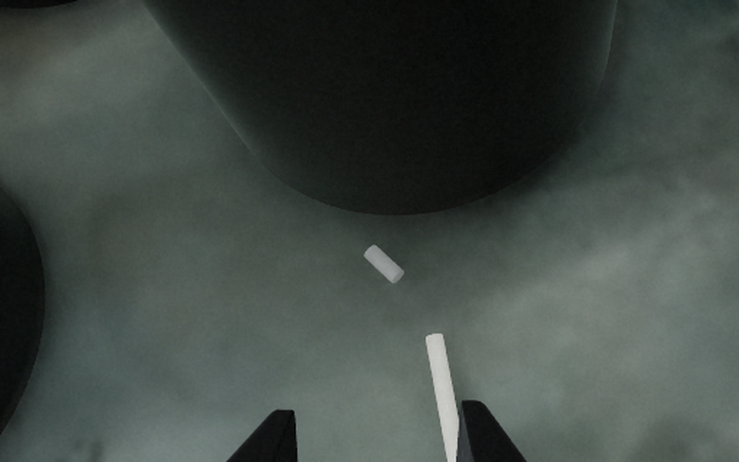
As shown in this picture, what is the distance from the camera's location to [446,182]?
0.158 meters

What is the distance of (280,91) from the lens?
0.128 m

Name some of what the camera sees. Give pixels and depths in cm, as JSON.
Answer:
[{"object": "white rod", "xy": [451, 433], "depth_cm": 15.0}]

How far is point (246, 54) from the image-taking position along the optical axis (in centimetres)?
12.0

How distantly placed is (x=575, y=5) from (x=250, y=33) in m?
0.053

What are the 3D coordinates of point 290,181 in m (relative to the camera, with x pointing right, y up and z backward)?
(-0.018, 0.011, -0.174)

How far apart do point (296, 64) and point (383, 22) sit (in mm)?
17

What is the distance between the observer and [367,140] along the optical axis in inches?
5.50

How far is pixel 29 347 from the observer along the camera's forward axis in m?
0.174

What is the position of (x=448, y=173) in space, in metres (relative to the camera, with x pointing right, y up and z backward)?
(0.016, 0.011, -0.155)

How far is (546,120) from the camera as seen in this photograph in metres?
0.154

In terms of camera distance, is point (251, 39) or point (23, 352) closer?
point (251, 39)

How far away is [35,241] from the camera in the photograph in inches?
7.34

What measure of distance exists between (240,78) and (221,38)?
12mm

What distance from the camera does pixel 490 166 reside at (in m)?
0.157

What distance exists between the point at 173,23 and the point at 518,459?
0.277 feet

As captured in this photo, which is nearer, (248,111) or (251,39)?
(251,39)

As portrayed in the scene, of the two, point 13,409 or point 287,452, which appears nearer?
point 287,452
